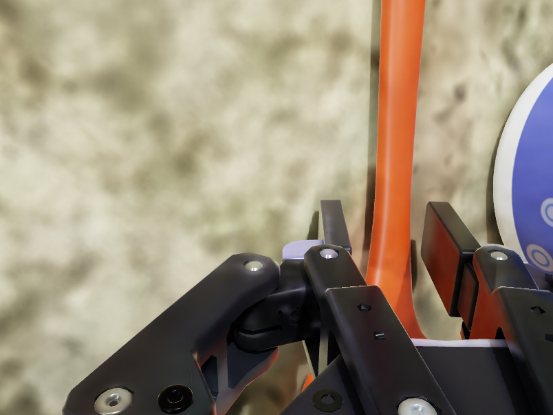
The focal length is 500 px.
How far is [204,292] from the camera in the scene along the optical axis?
111 millimetres

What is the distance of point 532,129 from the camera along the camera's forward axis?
177 millimetres

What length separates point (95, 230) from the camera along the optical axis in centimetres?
15.3

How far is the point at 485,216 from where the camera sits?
19.8 cm

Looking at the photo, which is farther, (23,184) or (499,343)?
(23,184)

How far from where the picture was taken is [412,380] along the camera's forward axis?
0.080 metres

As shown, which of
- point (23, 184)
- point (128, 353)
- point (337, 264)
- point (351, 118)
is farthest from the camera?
point (351, 118)

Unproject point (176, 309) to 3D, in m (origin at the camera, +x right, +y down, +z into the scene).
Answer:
(-0.021, 0.021, 0.105)

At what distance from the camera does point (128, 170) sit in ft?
0.504

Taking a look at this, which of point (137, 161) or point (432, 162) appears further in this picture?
point (432, 162)

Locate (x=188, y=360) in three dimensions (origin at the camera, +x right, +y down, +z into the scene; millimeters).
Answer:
(-16, 27, 91)

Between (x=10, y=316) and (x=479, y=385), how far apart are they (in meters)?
0.127

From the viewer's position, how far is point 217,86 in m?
0.159

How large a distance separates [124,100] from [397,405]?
116 mm

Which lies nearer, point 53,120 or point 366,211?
point 53,120

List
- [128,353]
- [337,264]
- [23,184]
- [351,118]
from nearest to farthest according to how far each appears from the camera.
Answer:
[128,353] → [337,264] → [23,184] → [351,118]

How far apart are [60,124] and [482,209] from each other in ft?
0.506

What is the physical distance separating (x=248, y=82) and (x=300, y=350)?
9.4 cm

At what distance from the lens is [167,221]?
159 mm

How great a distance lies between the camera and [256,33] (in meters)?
0.160

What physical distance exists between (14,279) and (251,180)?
0.075 m

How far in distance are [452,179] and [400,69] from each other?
0.171 ft

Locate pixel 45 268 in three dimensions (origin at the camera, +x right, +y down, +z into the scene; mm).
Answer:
(-67, 18, 150)
